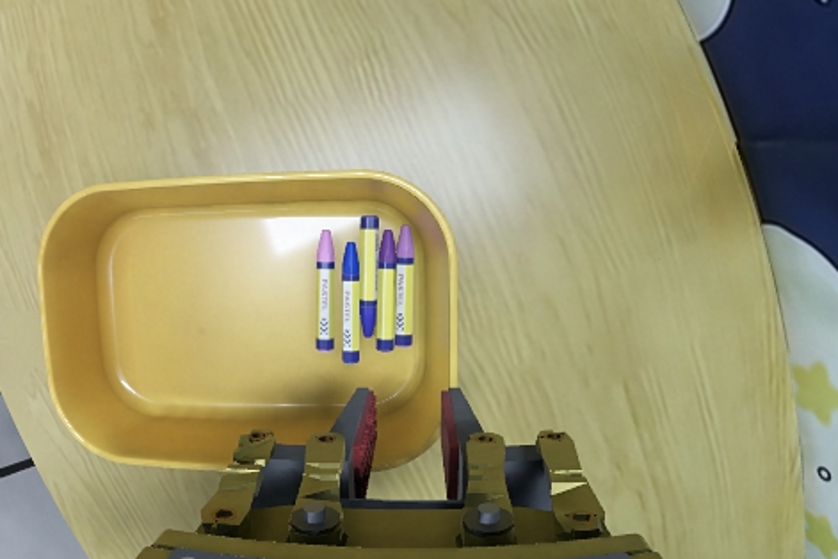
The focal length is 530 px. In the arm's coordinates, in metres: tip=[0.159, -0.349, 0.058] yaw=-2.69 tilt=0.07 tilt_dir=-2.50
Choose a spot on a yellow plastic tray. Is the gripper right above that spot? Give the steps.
Yellow plastic tray: pixel (201, 351)
Where the gripper would land: (397, 346)
Offset right in the picture ≈ -0.129 m
Offset up in the picture ≈ -0.004 m
Picture right, in the arm's axes = (cos(yaw), sin(yaw)) = (cos(-2.69), sin(-2.69)) = (-0.900, -0.436)
Picture up, in the arm's axes = (-sin(yaw), cos(yaw)) = (0.436, -0.900)
Move = offset right × picture right + offset up × picture up = -0.129 × (-0.900, -0.436) + (-0.004) × (0.436, -0.900) = (0.114, 0.060) m
Goal = tip + move = (0.159, -0.349) + (0.114, 0.060) = (0.273, -0.289) m
Length of the move = √(0.114² + 0.060²) = 0.129 m
Lined up (within 0.02 m)? 0.129 ≥ 0.02, so no
